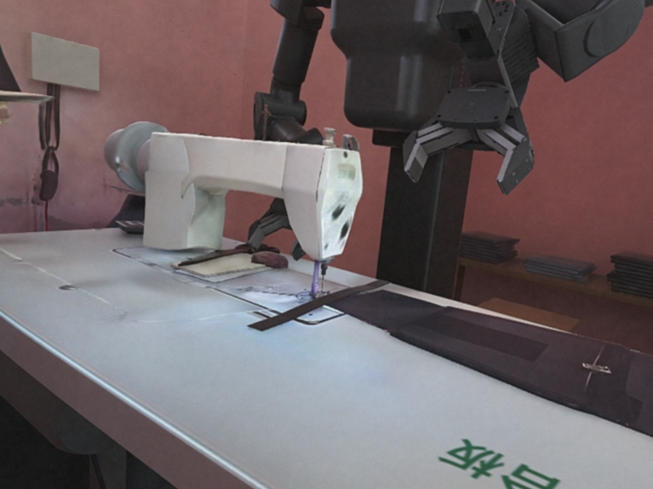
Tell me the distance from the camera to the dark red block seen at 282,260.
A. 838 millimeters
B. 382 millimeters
A

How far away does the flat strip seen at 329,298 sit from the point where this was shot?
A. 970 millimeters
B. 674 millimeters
B

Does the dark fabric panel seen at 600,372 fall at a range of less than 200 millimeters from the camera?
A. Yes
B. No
B

